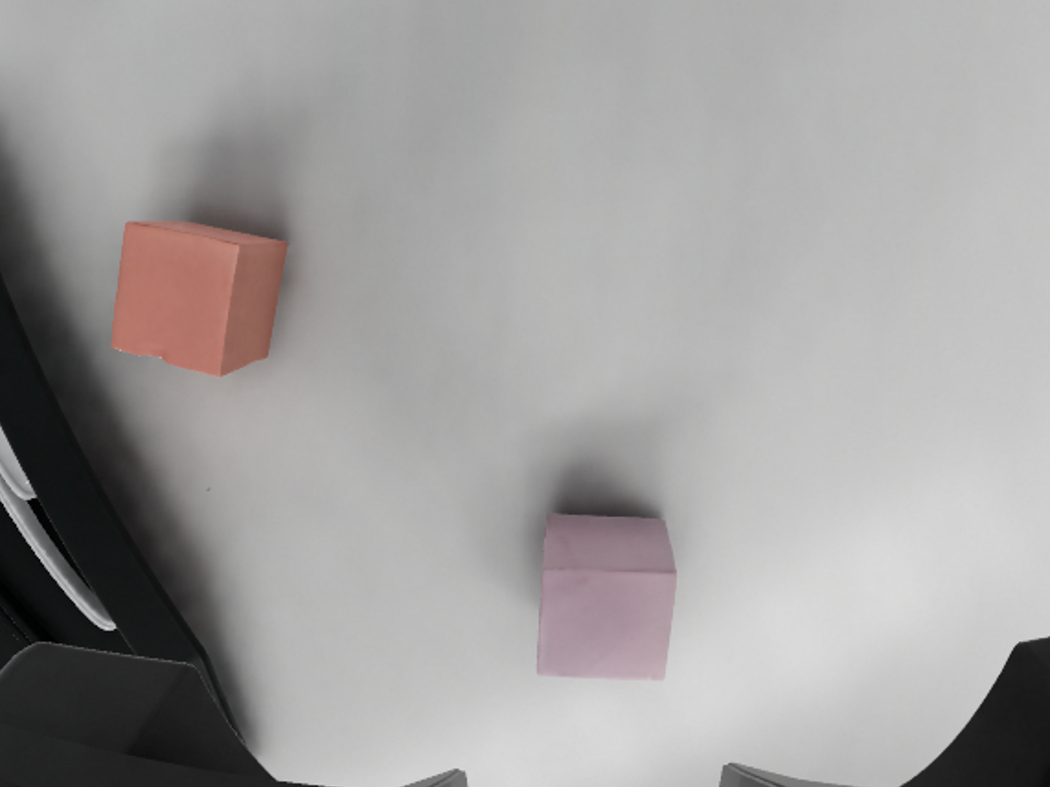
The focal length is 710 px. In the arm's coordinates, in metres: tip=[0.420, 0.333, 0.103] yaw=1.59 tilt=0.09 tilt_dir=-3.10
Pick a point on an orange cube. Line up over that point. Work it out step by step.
Orange cube: pixel (195, 298)
Going straight down, the gripper lands at: (589, 620)
Offset right in the image ≈ -0.096 m
Offset up in the image ≈ 0.106 m
Image right, in the arm's axes = (cos(yaw), sin(yaw)) = (cos(1.59), sin(1.59)) = (-0.019, 1.000)
Image up, in the arm's axes = (-sin(yaw), cos(yaw)) = (-1.000, -0.019)
Move = offset right × image right + offset up × image up = -0.096 × (-0.019, 1.000) + 0.106 × (-1.000, -0.019) = (-0.104, -0.098) m
Target = tip + move = (0.420, 0.333) + (-0.104, -0.098) = (0.316, 0.235) m
Length of the move = √((-0.104)² + (-0.098)²) = 0.143 m
Lined up before moving (within 0.02 m)? 0.143 ≥ 0.02, so no
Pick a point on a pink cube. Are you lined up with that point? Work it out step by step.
Pink cube: pixel (604, 558)
Going straight down, the gripper lands at: (589, 620)
Offset right in the image ≈ 0.004 m
Offset up in the image ≈ 0.036 m
Image right, in the arm's axes = (cos(yaw), sin(yaw)) = (cos(1.59), sin(1.59)) = (-0.019, 1.000)
Image up, in the arm's axes = (-sin(yaw), cos(yaw)) = (-1.000, -0.019)
Move = offset right × image right + offset up × image up = 0.004 × (-0.019, 1.000) + 0.036 × (-1.000, -0.019) = (-0.036, 0.003) m
Target = tip + move = (0.420, 0.333) + (-0.036, 0.003) = (0.384, 0.336) m
Length of the move = √((-0.036)² + 0.003²) = 0.036 m
Lined up (within 0.02 m)? 0.036 ≥ 0.02, so no
